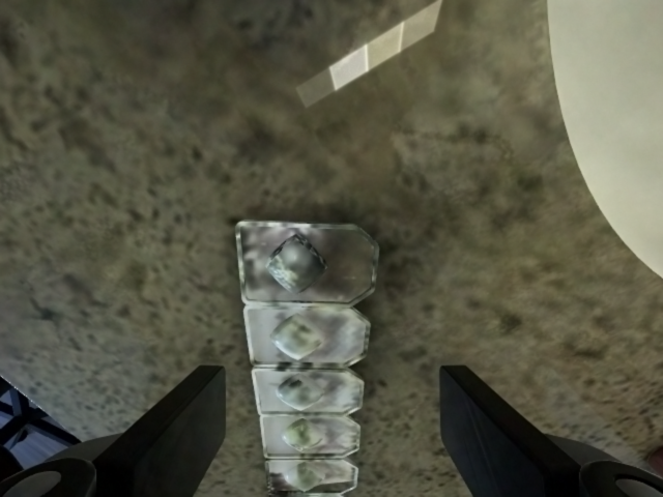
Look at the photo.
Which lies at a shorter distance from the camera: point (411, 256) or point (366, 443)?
Point (411, 256).
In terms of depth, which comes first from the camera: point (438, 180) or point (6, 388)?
Point (438, 180).
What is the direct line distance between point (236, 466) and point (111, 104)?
~15.5 cm.
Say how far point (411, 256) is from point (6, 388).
~69.0 cm.
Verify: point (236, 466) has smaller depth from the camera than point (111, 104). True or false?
False.
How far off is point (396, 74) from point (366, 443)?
~14.7 cm.
